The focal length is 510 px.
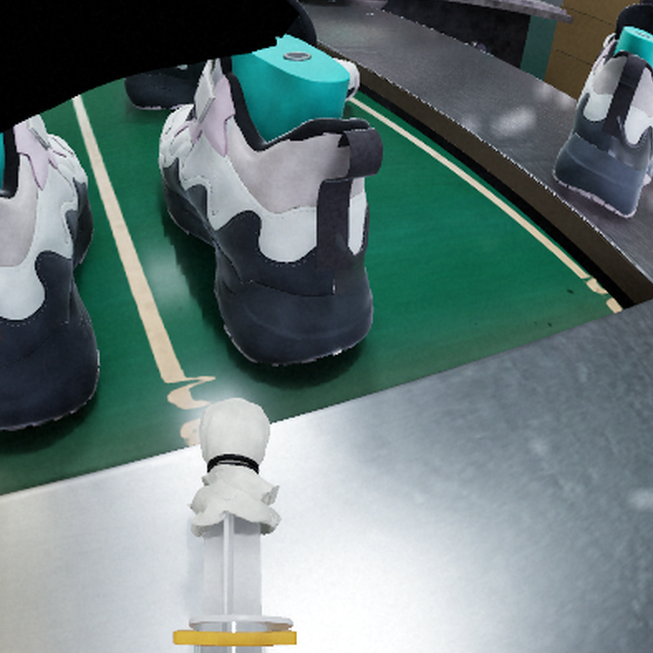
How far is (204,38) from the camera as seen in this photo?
0.050 feet

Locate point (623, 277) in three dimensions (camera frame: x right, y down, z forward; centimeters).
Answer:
(22.5, -4.0, 33.9)

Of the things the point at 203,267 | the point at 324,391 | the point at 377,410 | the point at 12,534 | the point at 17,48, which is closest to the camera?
the point at 17,48

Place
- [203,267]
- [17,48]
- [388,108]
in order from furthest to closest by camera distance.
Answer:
[388,108] → [203,267] → [17,48]

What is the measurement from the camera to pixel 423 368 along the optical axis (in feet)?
0.90

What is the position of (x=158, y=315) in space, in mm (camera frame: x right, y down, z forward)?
(-96, -7, 281)

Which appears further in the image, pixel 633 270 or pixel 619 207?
pixel 619 207

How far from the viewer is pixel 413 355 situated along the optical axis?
0.28m

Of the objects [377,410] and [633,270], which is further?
[633,270]

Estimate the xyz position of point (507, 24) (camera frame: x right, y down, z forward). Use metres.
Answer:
(0.577, -0.910, 1.294)

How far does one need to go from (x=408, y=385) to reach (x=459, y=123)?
1.134ft

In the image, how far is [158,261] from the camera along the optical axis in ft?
1.04

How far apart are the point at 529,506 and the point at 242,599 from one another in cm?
13.2

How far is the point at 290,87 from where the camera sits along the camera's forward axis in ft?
0.61

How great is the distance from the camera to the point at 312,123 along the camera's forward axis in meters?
0.18

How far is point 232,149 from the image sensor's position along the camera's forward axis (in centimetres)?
21.7

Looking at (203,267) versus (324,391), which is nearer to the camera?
(324,391)

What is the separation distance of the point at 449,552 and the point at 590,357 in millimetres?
144

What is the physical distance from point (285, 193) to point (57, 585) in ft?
0.57

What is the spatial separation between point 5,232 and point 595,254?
386mm

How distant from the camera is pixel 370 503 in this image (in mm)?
181

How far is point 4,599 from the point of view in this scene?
132 mm

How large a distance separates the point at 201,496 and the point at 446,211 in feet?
1.13
